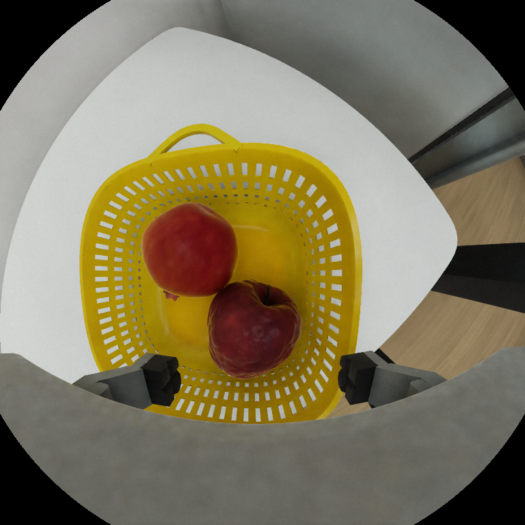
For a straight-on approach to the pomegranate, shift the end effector 49mm left and 56mm up.
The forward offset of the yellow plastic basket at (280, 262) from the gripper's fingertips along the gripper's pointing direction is 100mm.
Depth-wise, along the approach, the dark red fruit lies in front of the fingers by 34mm.
